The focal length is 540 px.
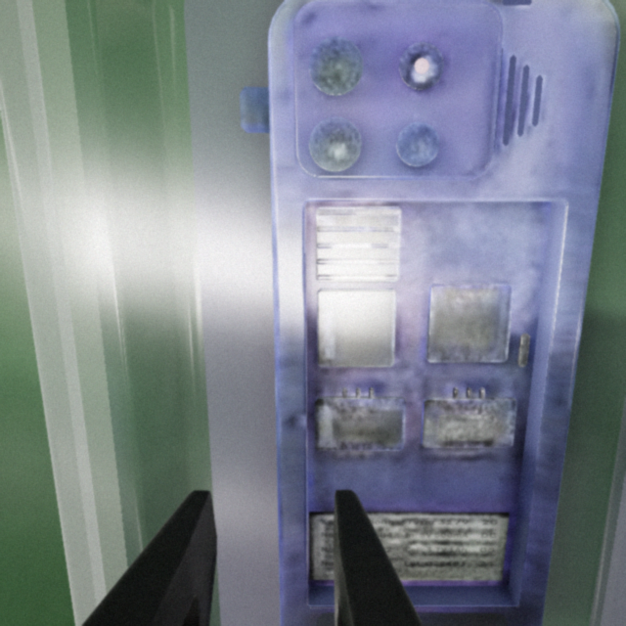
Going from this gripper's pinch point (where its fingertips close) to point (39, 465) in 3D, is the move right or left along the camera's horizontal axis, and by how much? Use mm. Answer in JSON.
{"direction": "left", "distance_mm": 54}

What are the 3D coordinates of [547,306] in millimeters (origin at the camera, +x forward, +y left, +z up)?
(96, -42, 1)

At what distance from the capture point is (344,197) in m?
0.09

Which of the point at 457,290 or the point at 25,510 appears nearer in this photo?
the point at 457,290

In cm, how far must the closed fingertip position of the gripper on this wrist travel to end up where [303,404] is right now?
1.9

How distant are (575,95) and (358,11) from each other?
36 millimetres

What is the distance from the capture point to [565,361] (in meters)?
0.10

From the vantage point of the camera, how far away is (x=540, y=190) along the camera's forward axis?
0.289 ft

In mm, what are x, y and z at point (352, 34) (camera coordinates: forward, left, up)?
(80, -6, 41)

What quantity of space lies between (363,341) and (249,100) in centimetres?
4.8

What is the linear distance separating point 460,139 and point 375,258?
0.079 ft

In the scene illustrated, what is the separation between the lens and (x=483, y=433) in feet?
0.34

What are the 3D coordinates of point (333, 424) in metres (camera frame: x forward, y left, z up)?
(0.104, -0.004, -0.022)

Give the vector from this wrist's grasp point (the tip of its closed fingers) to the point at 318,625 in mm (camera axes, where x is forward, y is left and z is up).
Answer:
(20, -8, -30)

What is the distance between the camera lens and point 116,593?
61mm

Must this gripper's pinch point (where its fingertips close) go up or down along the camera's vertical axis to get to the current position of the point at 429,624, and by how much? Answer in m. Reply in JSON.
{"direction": "down", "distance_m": 0.030}

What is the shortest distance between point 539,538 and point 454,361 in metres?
0.04

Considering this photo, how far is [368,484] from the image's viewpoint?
4.27 inches

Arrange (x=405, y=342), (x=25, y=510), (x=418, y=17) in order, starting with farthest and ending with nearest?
1. (x=25, y=510)
2. (x=405, y=342)
3. (x=418, y=17)

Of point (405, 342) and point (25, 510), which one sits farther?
point (25, 510)

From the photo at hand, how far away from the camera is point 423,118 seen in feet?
0.27

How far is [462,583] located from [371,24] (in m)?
0.11

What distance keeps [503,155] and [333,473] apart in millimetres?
67

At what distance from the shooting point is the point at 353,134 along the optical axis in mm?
84

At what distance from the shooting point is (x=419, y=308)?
9.9 cm

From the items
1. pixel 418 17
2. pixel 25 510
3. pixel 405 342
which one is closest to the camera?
pixel 418 17
